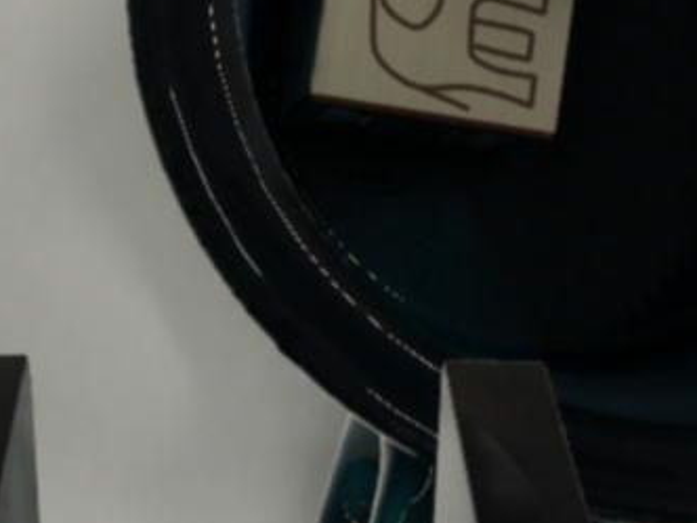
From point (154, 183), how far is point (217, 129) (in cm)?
9.5

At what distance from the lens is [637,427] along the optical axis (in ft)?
0.572

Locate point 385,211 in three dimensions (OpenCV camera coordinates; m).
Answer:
(0.005, -0.007, 0.252)

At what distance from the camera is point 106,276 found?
0.868ft

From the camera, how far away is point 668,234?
0.254 meters

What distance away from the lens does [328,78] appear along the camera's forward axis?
0.719ft

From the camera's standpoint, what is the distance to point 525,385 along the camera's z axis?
5.02 inches

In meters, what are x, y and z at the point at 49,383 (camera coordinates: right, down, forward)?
(-0.042, 0.017, 0.264)

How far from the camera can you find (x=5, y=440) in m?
0.120

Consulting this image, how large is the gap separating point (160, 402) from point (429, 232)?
0.149 ft

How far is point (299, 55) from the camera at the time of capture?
0.236 m

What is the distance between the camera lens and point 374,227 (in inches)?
9.90

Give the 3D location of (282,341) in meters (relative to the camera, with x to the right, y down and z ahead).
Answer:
(-0.006, 0.007, 0.174)

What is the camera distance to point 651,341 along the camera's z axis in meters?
0.253

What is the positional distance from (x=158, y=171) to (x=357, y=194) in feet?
0.102

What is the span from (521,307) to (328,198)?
29mm
